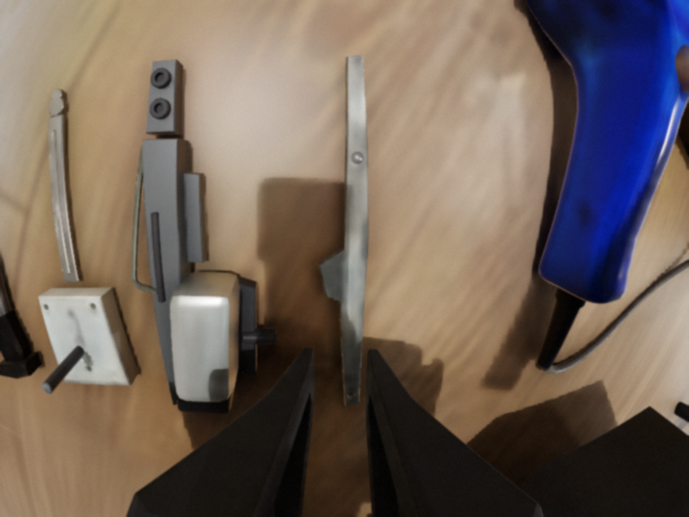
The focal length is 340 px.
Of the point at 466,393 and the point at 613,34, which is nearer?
the point at 613,34

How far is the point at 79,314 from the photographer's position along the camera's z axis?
0.086 meters

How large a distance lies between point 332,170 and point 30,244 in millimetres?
113

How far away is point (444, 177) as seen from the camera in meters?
0.108

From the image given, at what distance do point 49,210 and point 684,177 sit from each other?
1.086 feet

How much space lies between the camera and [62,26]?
0.067 meters

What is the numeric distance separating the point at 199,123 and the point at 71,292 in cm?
7.1

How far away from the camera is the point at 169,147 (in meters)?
0.078

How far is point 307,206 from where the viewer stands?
0.102 meters

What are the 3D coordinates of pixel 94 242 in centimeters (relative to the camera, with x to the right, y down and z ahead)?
(-8.3, -0.5, 9.1)

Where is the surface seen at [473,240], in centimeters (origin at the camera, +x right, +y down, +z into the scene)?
(4.6, -0.6, 11.6)

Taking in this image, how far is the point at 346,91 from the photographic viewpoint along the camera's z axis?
0.092 m

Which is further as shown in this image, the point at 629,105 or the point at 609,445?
the point at 609,445

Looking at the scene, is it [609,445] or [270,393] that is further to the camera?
[609,445]

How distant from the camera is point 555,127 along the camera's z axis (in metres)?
0.111

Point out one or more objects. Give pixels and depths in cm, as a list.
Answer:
- metal bracket (79, 312): 8.6 cm
- silver metal bar (339, 271): 10.7 cm
- power cable (607, 334): 14.5 cm

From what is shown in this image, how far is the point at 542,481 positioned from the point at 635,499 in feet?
0.139

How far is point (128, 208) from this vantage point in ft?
0.299
